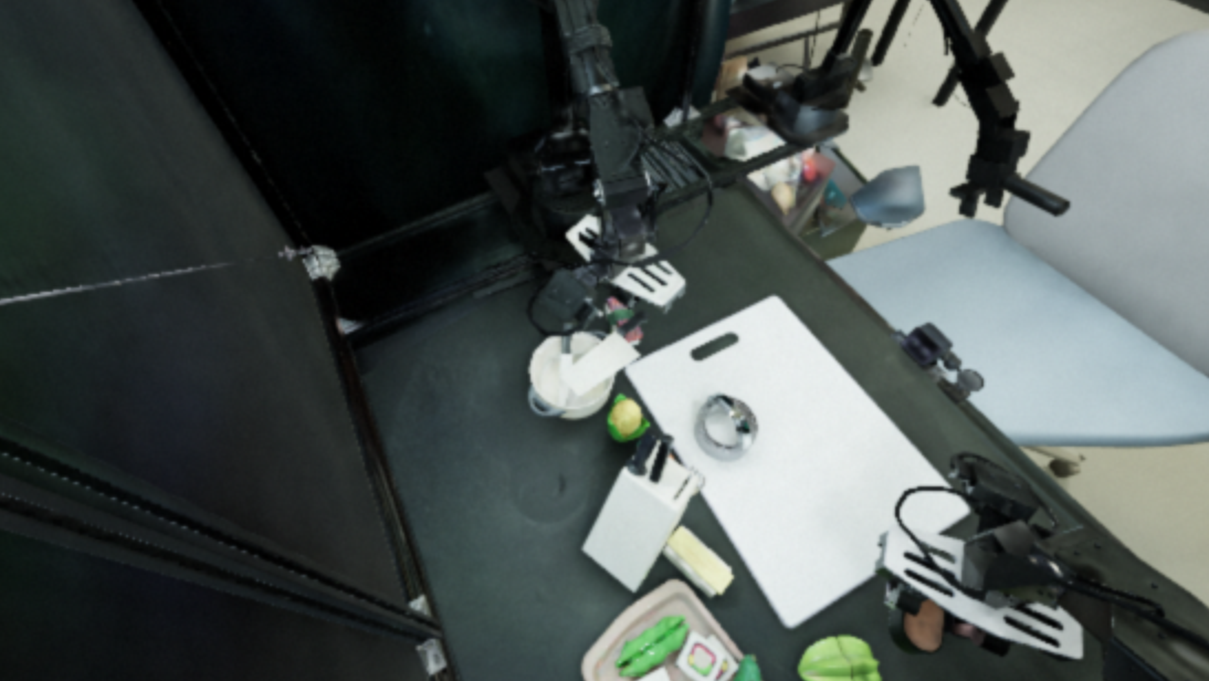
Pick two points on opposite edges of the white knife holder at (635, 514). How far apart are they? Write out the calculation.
Actual size ≈ 7.4 cm
Opposite edges: (607, 497), (669, 534)
Size in the image = √((669 - 607)² + (534 - 497)²) = 72 px
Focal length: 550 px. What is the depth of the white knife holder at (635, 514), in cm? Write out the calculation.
Distance from the camera = focal length × actual size / size in the image = 550 × 7.4 / 72 = 56.5 cm
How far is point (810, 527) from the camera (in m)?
0.67
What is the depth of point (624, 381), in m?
0.81
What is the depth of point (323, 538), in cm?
45.7
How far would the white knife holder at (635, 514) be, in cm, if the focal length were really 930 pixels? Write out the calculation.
Distance from the camera = focal length × actual size / size in the image = 930 × 7.4 / 72 = 95.6 cm
